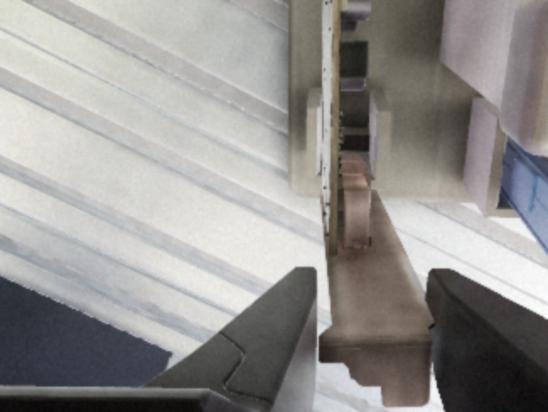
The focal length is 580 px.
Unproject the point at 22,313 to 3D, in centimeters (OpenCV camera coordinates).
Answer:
(-56.3, 24.2, 132.4)

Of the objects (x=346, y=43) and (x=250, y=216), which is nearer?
(x=346, y=43)

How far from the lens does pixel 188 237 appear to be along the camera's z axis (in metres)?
0.290

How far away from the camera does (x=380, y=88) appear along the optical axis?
9.73 inches

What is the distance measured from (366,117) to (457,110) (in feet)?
0.126

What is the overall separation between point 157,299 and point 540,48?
23.9cm

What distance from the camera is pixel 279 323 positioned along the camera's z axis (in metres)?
0.077

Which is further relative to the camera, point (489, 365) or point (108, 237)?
point (108, 237)

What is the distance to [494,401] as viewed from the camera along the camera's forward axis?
0.074 metres

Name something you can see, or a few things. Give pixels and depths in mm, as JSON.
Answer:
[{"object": "graphics card", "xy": [398, 328], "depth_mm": 97}]

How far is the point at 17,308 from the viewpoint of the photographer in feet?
4.333

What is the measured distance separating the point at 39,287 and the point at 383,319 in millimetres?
253

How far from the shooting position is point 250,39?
254 millimetres

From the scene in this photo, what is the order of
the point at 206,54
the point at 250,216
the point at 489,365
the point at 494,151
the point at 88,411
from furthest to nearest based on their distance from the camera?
the point at 250,216 > the point at 206,54 > the point at 494,151 > the point at 489,365 > the point at 88,411

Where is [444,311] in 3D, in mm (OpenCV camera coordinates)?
(27, 17, 92)

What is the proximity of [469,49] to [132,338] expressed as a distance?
1245 mm

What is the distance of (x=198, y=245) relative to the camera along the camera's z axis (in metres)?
0.291

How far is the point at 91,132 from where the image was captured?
0.905 feet
